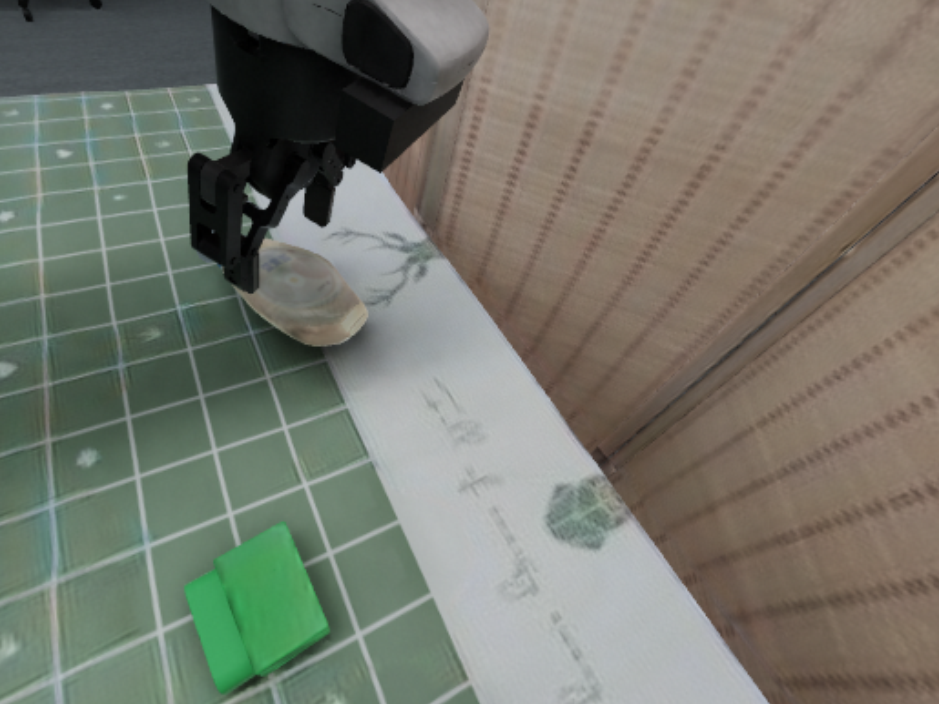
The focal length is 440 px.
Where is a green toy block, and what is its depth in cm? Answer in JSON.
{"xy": [239, 644], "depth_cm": 22.2}
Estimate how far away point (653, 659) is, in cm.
26.6
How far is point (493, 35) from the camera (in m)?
0.471
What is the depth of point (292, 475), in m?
0.305
